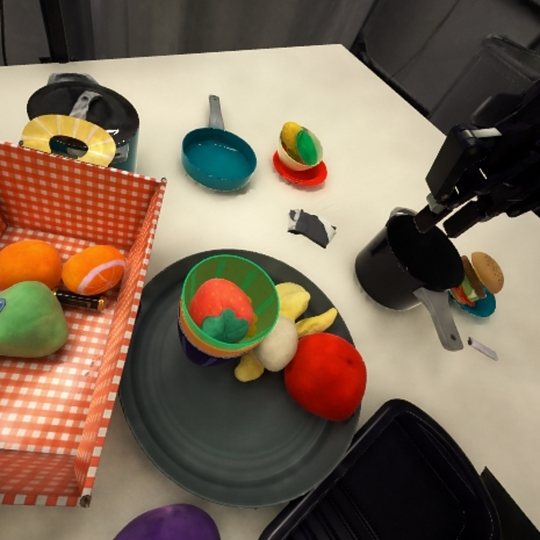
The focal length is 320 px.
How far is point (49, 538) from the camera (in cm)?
23.7
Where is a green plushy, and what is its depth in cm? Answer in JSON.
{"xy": [28, 330], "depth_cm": 24.8}
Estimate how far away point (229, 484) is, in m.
0.276
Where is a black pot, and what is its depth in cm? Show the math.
Pixel: (430, 267)
Edges: (404, 309), (451, 242)
Size in pixels = √((451 - 404)² + (309 - 242)²) = 82 px
Actual size ≈ 11.1 cm
Depth = focal length × actual size / size in pixels = 320 × 11.1 / 82 = 43.3 cm
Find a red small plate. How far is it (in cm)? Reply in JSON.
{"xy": [316, 174], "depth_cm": 54.1}
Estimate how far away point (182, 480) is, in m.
0.250
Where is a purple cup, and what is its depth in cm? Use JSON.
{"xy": [199, 354], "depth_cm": 26.0}
